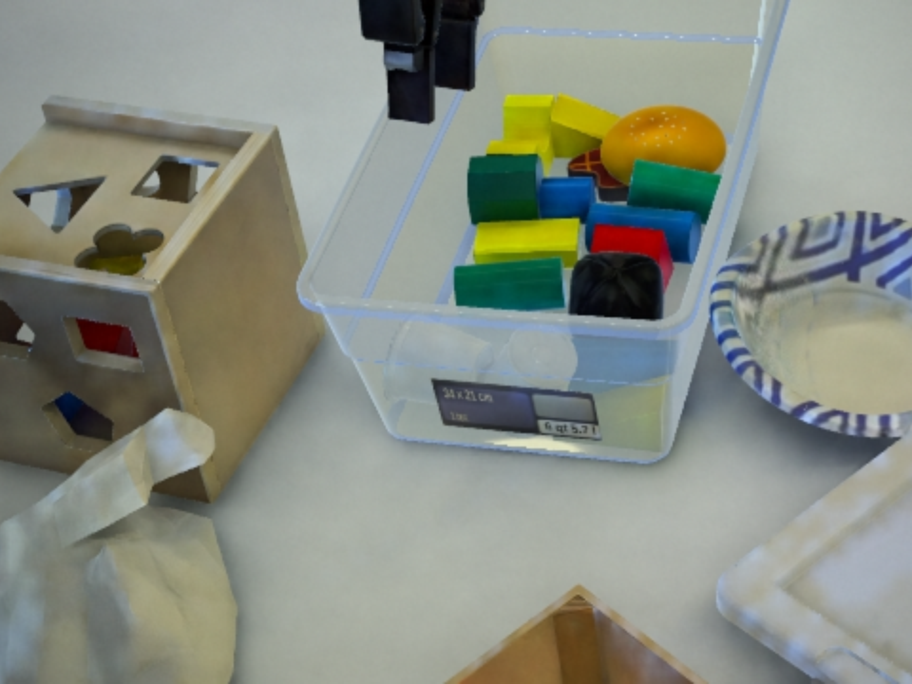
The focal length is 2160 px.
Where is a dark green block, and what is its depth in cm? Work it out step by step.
Pixel: (498, 190)
Edge pixels: (504, 156), (507, 220)
Size in pixels = sqrt((507 - 504)^2 + (220 - 156)^2) = 64 px
Real size ≈ 3.7 cm
Depth = focal length * real size / size in pixels = 2160 * 3.7 / 64 = 124.9 cm
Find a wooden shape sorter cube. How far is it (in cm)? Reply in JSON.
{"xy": [215, 291], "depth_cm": 108.2}
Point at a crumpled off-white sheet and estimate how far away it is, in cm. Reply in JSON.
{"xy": [145, 624], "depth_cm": 100.5}
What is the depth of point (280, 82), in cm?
140.7
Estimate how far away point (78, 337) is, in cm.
107.6
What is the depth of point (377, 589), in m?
1.057
